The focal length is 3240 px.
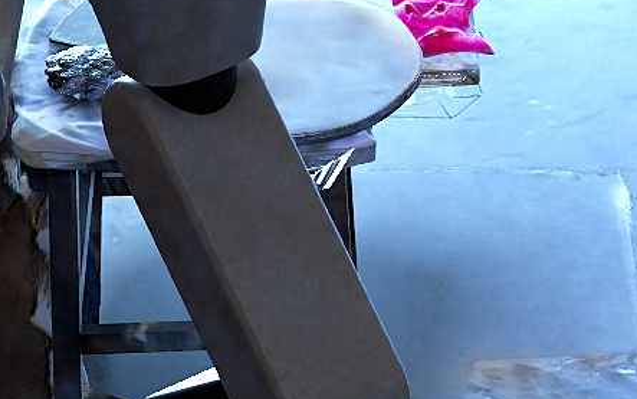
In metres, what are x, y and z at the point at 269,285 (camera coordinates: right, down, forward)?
(-0.057, 0.101, 3.827)

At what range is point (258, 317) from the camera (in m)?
3.81

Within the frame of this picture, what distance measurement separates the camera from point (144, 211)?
12.865 feet

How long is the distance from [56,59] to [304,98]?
1.157ft

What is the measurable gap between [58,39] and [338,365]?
875 mm

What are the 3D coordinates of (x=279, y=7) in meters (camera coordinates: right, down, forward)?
(-0.054, -0.266, 4.519)

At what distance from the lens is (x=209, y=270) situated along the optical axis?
382.9 cm

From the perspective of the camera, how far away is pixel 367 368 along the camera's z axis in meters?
3.84

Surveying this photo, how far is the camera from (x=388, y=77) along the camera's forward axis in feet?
14.28

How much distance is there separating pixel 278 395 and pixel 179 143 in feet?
1.05

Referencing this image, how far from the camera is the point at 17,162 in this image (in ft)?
15.00

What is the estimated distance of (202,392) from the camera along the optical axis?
401.5cm

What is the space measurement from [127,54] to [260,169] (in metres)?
0.22

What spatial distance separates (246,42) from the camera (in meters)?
3.83

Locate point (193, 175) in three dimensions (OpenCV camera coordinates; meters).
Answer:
(-0.147, -0.029, 3.831)

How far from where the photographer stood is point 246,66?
390.2 cm

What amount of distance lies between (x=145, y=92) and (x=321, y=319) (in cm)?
33.8
